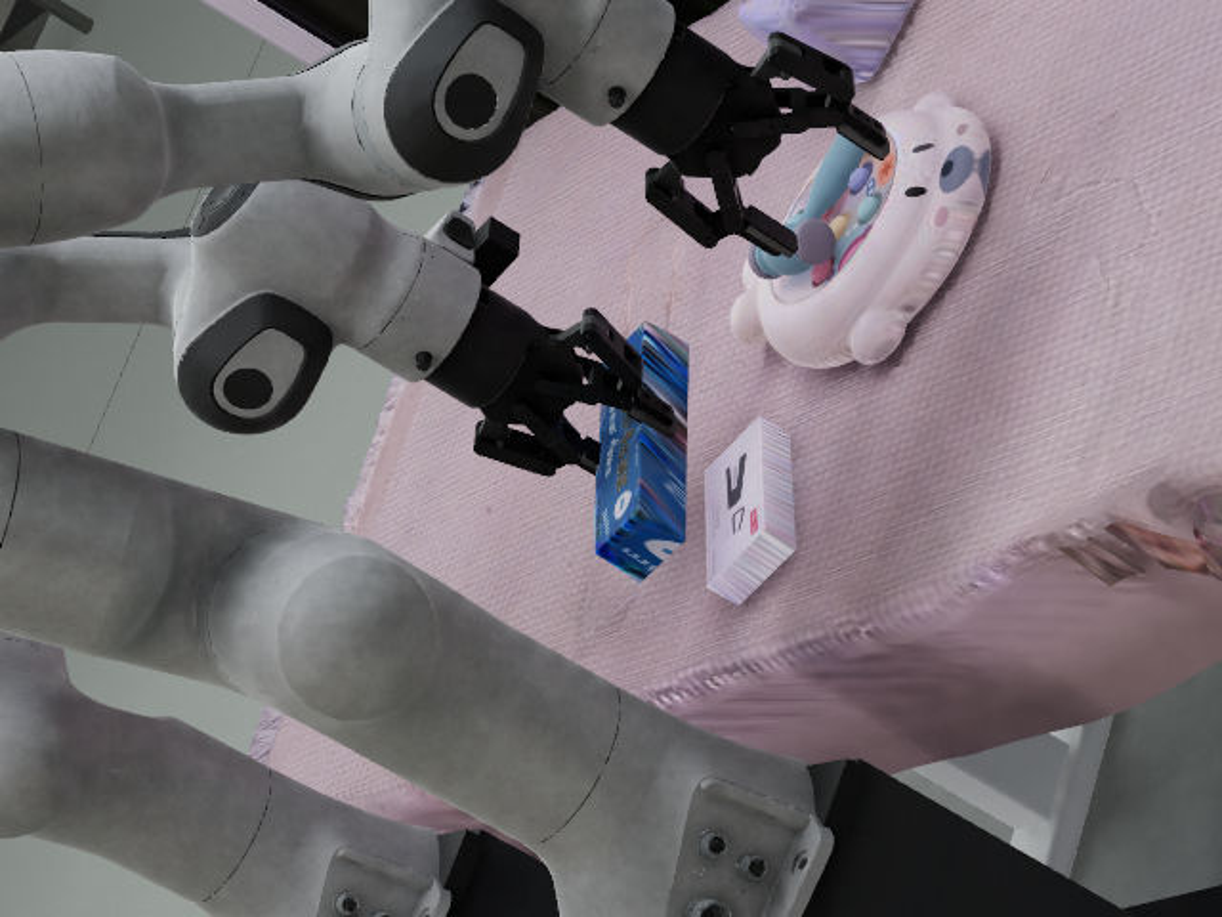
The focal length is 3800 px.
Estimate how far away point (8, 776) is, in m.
2.513
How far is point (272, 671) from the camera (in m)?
2.109
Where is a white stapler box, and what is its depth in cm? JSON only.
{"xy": [741, 490], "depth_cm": 257.8}
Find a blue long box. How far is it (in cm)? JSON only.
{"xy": [642, 543], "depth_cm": 250.9}
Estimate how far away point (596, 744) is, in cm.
223.8
